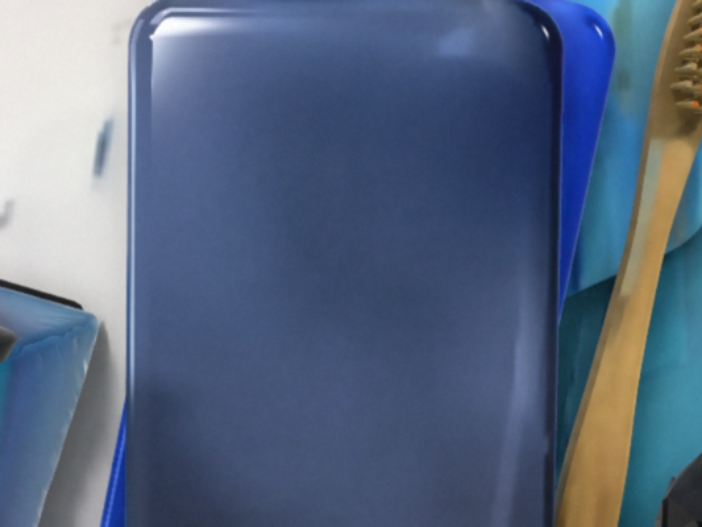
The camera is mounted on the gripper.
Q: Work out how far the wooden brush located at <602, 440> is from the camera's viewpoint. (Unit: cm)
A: Depth: 18.3 centimeters.
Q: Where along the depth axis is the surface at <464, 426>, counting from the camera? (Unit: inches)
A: 6.5 inches, roughly.
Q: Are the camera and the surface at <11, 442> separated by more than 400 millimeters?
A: No
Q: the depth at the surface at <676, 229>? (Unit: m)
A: That's 0.186 meters.
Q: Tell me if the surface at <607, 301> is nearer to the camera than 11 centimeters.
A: No
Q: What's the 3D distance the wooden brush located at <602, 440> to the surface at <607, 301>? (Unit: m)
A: About 0.030 meters, straight-line.
